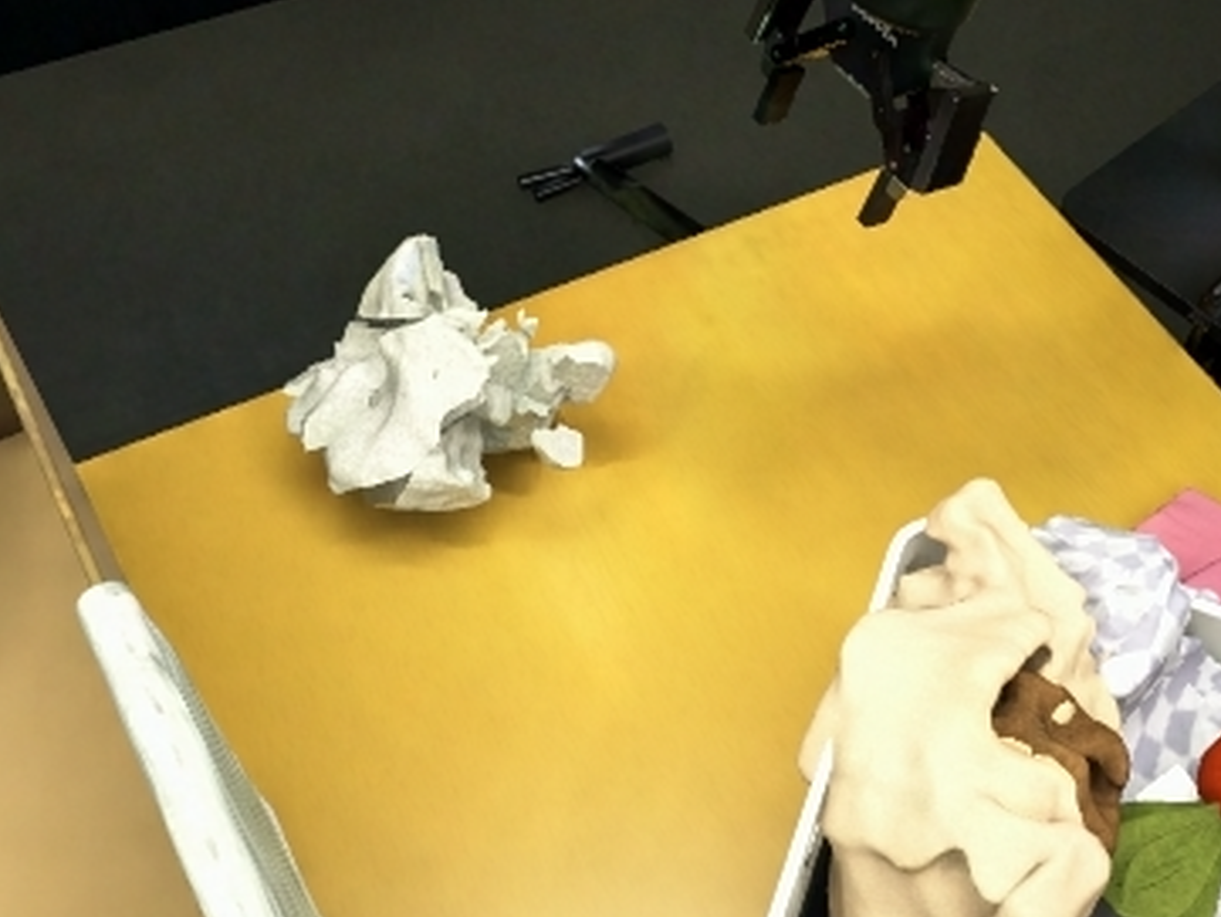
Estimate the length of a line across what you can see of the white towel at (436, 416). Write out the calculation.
True size ≈ 14.0 cm
Endpoints: (381, 507), (496, 321)
Apparent size = sqrt((496 - 381)^2 + (507 - 321)^2) = 219 px
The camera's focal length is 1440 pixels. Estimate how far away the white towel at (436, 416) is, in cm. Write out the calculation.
Depth = focal length * true size / apparent size = 1440 * 14.0 / 219 = 92.1 cm
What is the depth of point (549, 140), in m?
2.243
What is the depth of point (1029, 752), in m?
0.708
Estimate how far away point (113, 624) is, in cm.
62.3
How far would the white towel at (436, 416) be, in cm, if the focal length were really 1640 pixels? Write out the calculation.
Depth = focal length * true size / apparent size = 1640 * 14.0 / 219 = 104.8 cm
